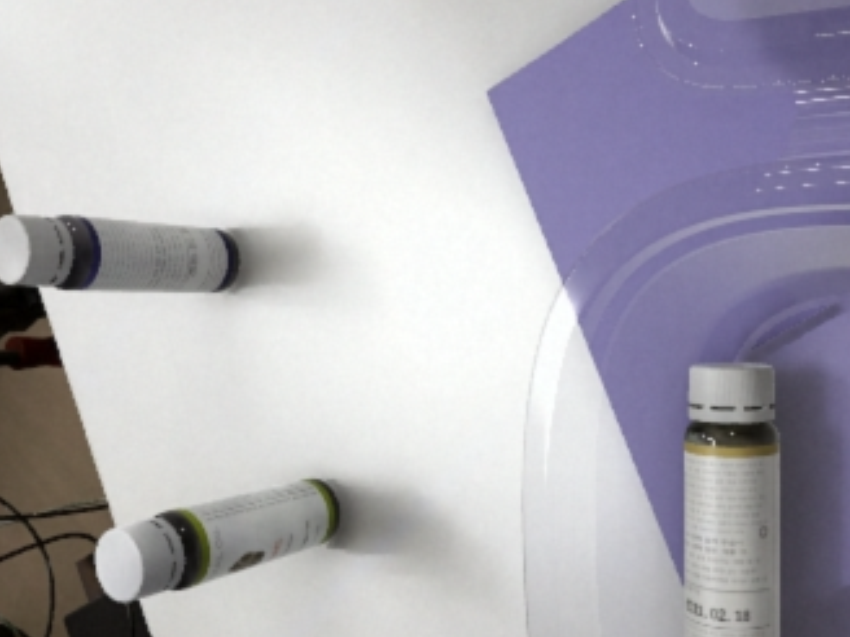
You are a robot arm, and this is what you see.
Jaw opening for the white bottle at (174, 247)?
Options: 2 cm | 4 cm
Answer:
2 cm
